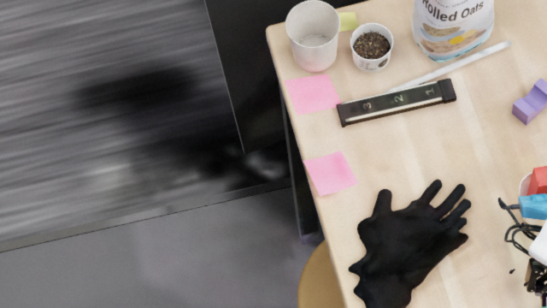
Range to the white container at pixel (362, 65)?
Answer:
2.63 m.
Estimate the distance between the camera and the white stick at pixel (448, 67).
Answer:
2.63 m.
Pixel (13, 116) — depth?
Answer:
3.84 m.
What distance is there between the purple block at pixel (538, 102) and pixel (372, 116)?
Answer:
0.31 m.
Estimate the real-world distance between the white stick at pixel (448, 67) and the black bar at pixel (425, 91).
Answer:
0.07 m.
